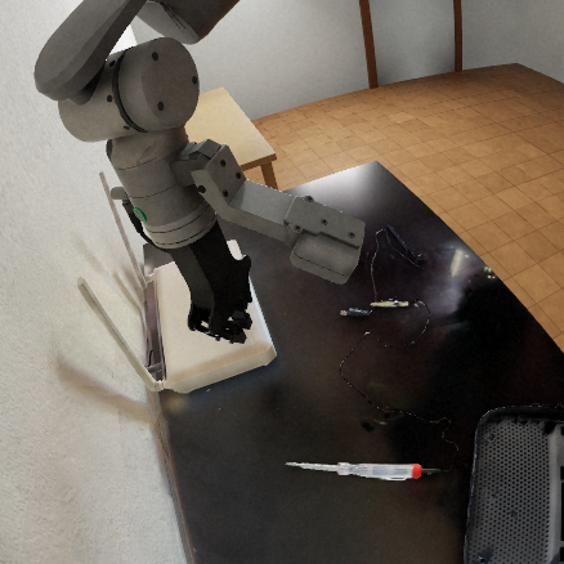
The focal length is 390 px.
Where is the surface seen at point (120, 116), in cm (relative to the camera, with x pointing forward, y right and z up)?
(19.8, -9.3, 9.5)

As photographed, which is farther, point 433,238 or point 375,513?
point 433,238

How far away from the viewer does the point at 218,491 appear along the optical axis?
34.7cm

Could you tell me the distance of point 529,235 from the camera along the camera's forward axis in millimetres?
1463

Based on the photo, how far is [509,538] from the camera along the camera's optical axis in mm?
249

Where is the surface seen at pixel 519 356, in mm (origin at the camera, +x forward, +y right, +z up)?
(374, 265, -82)

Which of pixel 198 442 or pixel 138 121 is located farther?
pixel 198 442

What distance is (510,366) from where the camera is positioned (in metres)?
0.369

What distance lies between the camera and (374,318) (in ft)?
1.487

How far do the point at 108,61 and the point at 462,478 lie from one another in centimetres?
43.0

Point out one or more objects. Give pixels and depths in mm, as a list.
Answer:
- clear tester screwdriver [386, 470]: 319 mm
- white router [205, 358]: 417 mm
- black perforated router case [528, 550]: 234 mm

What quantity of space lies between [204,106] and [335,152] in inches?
31.63

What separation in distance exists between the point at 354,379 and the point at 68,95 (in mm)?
365

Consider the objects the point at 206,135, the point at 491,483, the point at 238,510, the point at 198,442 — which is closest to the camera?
the point at 491,483

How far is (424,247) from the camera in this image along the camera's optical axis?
1.689 feet

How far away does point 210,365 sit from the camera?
0.413 m

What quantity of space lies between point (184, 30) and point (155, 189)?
0.359 ft

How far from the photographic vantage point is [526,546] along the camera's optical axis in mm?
238
